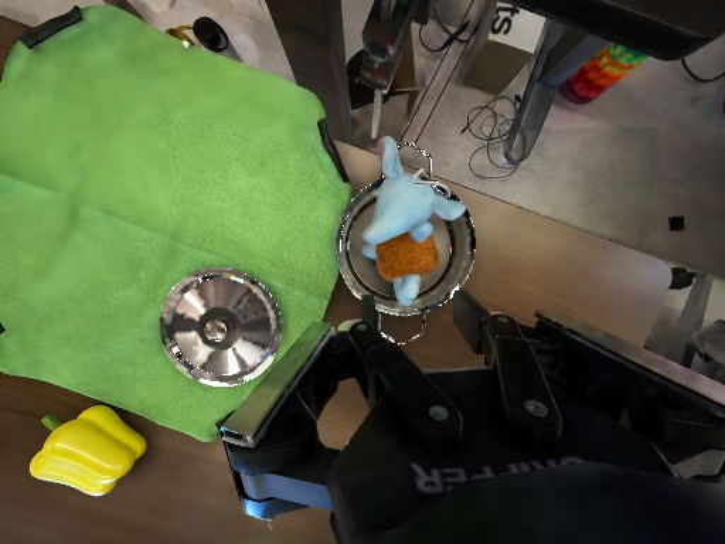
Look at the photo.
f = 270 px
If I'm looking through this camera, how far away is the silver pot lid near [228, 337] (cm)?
That's 22.0 cm.

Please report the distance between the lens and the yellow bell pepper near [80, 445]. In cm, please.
The depth is 19.6 cm.

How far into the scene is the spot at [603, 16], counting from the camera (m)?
About 0.146 m from the camera.

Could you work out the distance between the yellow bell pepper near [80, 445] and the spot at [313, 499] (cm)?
Approximately 23.6 cm.

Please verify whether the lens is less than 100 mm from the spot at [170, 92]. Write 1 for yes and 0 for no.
0

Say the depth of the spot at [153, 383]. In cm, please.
The depth is 22.9 cm.

